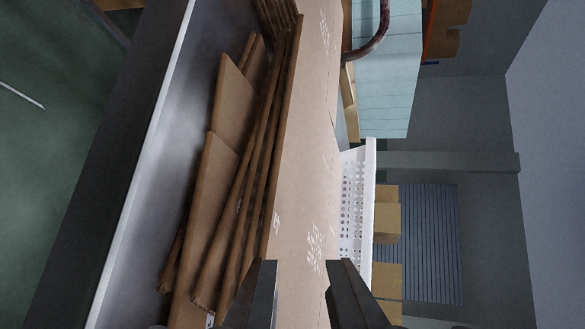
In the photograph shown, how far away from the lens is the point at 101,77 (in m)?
1.100

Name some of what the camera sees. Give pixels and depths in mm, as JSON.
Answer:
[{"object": "trolley", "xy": [346, 57], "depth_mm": 1010}]

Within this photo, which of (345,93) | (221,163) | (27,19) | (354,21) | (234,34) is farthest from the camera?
(345,93)

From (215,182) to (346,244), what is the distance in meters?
0.408

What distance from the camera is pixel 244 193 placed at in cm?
23.0

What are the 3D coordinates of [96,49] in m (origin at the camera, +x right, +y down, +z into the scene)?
(-0.631, -0.372, 1.077)

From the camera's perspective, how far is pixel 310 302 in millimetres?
325

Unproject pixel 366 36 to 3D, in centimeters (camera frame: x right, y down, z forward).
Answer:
(23.8, -41.3, 108.4)

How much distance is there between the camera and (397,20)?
3.535 ft

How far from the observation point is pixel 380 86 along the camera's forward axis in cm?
121.1

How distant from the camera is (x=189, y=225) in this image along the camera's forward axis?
20.6 cm

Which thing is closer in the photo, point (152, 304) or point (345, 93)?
point (152, 304)

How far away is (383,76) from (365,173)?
677mm

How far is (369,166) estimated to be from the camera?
588 millimetres

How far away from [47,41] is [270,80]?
0.941 meters

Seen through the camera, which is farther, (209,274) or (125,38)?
(125,38)

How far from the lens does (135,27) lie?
4.080ft

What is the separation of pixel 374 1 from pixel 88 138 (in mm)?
1033
